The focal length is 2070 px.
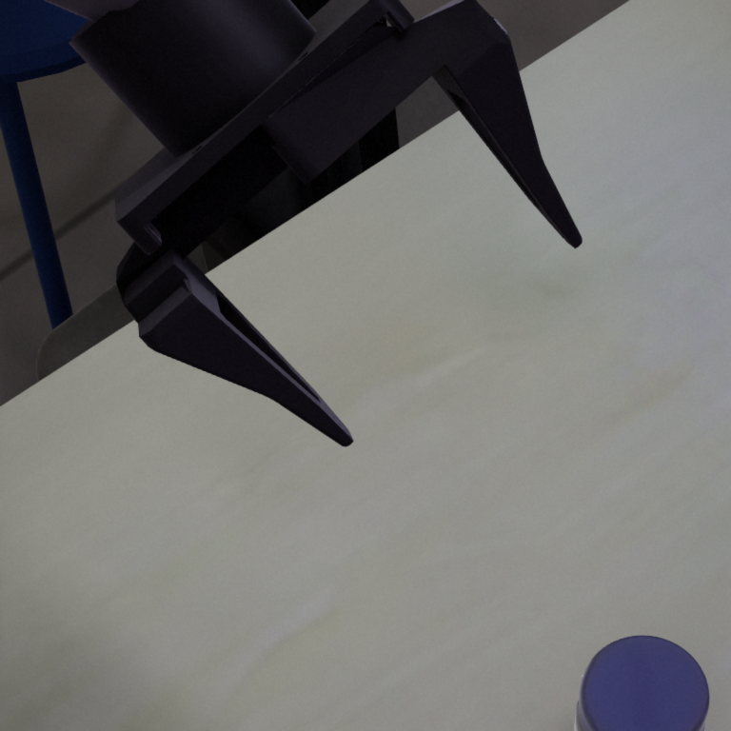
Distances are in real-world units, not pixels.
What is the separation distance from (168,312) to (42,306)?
1418 mm

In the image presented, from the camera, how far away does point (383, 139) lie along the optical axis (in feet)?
5.04

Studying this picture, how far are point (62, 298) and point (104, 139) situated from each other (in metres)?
0.34

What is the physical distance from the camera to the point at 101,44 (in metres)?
0.59

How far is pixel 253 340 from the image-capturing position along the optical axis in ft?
2.11

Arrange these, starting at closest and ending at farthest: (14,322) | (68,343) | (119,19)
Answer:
(119,19)
(68,343)
(14,322)

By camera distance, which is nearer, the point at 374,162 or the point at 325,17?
the point at 325,17

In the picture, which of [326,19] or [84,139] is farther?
[84,139]

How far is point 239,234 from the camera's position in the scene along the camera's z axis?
166.1 centimetres

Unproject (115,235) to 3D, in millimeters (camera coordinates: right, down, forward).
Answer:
(-245, -127, 2024)

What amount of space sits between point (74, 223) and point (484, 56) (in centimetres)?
148.6

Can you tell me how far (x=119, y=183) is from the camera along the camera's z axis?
205.7 cm

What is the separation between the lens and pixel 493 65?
588 mm

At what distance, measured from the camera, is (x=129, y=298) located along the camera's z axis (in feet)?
2.02

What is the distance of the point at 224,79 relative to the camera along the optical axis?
0.58 metres

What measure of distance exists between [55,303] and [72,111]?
1.224 ft

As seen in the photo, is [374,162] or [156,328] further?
[374,162]

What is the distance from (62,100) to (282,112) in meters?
1.57

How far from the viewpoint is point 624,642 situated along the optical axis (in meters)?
0.85

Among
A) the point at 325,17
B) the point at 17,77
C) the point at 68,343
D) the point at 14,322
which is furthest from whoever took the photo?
the point at 14,322

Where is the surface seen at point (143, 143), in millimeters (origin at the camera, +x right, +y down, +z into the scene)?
(-224, -224, 2081)

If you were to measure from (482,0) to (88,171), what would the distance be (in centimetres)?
44.6

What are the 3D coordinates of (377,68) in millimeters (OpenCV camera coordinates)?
(3, -84, 586)
